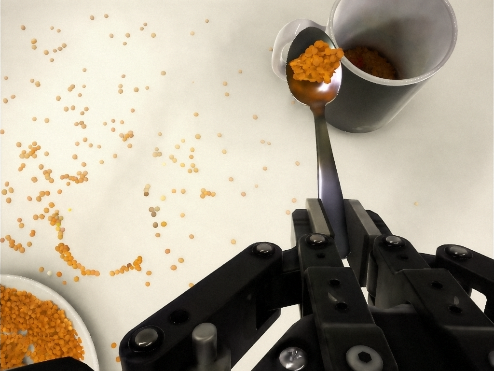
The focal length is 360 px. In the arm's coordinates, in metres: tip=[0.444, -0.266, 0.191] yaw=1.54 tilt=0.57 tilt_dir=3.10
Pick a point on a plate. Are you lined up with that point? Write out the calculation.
Plate: pixel (18, 282)
Where the gripper would land: (295, 239)
Offset right in the image ≈ -0.235 m
Offset up in the image ≈ -0.040 m
Image right, in the arm's axes = (cos(yaw), sin(yaw)) = (cos(1.54), sin(1.54)) = (0.031, 1.000)
Image up, in the arm's axes = (-sin(yaw), cos(yaw)) = (-1.000, 0.031)
Move = offset right × image right + offset up × image up = -0.235 × (0.031, 1.000) + (-0.040) × (-1.000, 0.031) = (0.033, -0.236) m
New position = tip + move = (0.444, -0.266) + (0.033, -0.236) = (0.477, -0.502) m
Distance to move = √(0.033² + (-0.236)²) = 0.238 m
Lined up (within 0.02 m)? 0.238 ≥ 0.02, so no
